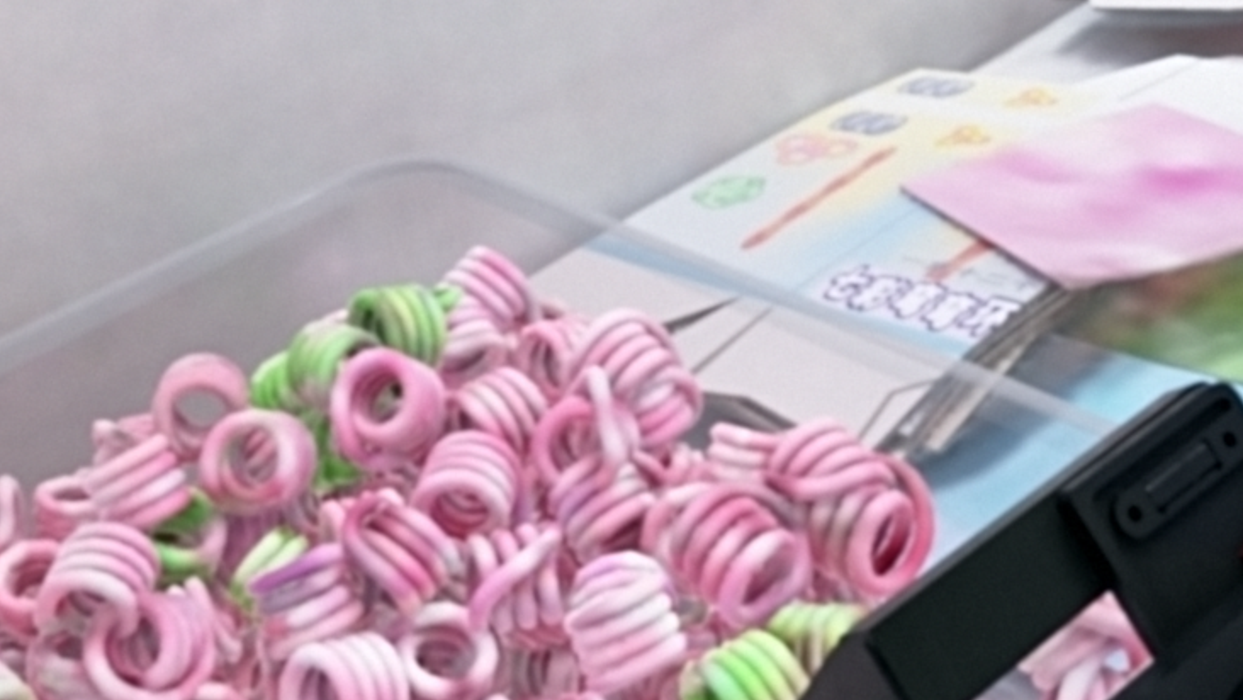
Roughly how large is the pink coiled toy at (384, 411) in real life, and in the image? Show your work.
Actual size: about 4.3 cm
Endpoints: (358, 465), (410, 360)
Size in pixels = sqrt((410 - 358)^2 + (465 - 360)^2) = 117 px
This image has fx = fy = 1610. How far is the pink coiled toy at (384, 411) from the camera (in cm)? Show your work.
Distance from the camera = focal length * actual size / size in pixels = 1610 * 4.3 / 117 = 59.2 cm
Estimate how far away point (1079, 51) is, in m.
1.022
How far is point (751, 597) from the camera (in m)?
0.527
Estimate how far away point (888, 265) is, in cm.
74.6
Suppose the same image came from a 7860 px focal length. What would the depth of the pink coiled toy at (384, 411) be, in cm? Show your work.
Distance from the camera = focal length * actual size / size in pixels = 7860 * 4.3 / 117 = 288.9 cm
